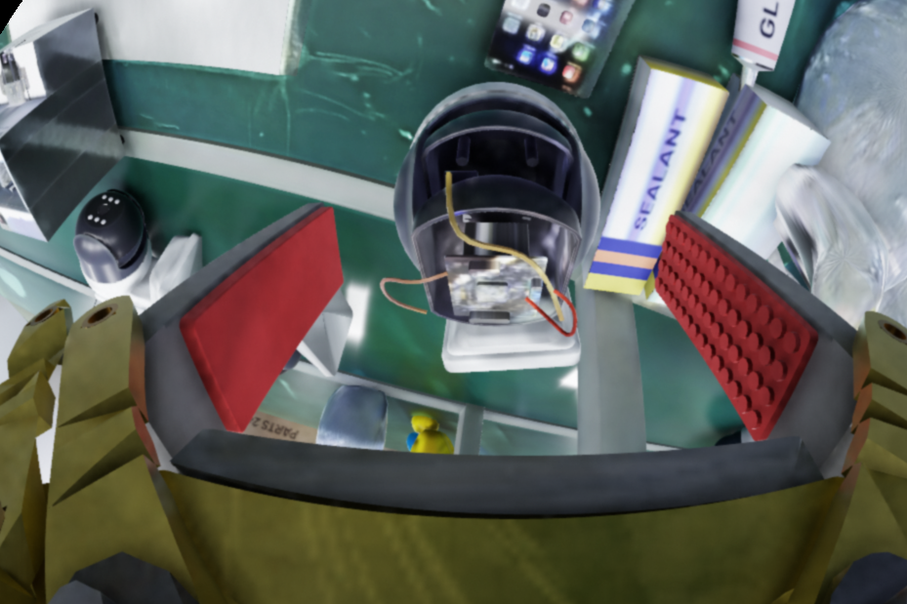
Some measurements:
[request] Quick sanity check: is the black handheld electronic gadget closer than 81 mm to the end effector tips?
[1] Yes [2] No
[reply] 2
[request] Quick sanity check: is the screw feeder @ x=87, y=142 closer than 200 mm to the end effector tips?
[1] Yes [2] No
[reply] 2
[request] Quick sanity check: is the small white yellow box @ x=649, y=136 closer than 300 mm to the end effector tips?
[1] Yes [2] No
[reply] 1
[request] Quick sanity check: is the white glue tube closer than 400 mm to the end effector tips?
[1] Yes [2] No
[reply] 1
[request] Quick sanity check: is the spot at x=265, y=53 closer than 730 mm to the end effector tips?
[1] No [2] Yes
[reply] 2
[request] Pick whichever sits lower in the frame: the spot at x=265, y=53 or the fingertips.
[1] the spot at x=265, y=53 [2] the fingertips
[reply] 2
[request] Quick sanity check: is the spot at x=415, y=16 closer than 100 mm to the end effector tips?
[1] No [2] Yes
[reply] 1
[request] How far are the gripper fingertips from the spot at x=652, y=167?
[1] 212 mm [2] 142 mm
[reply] 1
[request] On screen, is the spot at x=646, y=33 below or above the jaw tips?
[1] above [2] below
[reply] 1
